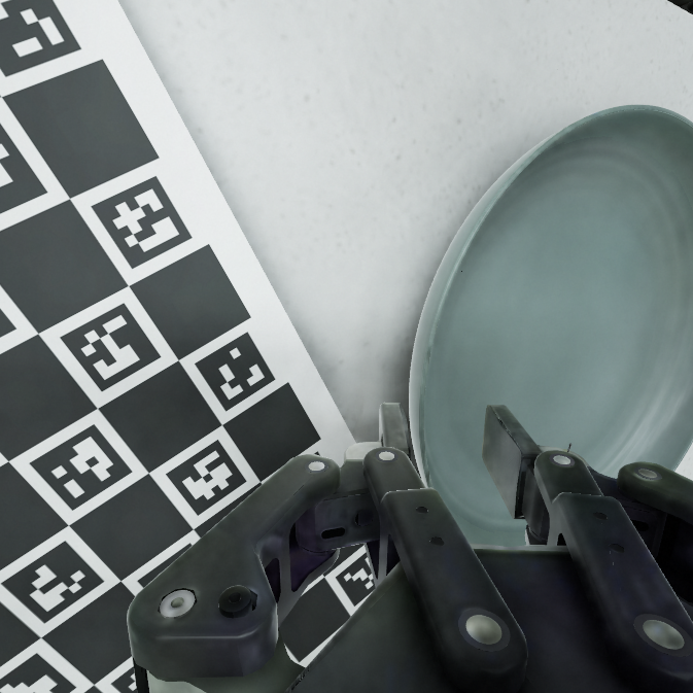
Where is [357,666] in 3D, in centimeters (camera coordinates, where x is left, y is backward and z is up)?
(-0.2, -6.7, -4.7)

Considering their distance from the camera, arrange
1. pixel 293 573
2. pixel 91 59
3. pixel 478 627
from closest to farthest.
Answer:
pixel 478 627
pixel 293 573
pixel 91 59

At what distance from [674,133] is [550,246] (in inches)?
3.19

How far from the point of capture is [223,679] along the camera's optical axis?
0.071 metres

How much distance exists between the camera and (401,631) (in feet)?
0.239

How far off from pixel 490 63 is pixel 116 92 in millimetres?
160

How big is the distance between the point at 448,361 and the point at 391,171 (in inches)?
3.79

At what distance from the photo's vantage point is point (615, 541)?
0.084m

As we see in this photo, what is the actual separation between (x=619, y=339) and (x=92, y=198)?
29.7 centimetres

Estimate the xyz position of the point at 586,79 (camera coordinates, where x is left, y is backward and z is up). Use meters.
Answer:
(-0.123, -0.239, 0.137)

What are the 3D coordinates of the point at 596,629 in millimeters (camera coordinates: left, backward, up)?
(-40, -73, -45)

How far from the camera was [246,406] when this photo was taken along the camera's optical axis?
0.177m

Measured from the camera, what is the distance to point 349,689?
6.4cm

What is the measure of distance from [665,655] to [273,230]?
166 mm

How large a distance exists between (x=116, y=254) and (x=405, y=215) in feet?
0.398

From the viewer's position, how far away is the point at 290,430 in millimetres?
187

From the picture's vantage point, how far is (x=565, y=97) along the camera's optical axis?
0.235 meters

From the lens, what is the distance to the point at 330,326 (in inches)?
8.10

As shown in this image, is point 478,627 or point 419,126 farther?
point 419,126

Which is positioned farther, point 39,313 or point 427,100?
point 427,100

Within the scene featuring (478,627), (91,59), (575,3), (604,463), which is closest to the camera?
(478,627)

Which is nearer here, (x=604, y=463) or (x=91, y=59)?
(x=91, y=59)

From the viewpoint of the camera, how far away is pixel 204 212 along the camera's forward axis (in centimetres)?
15.8
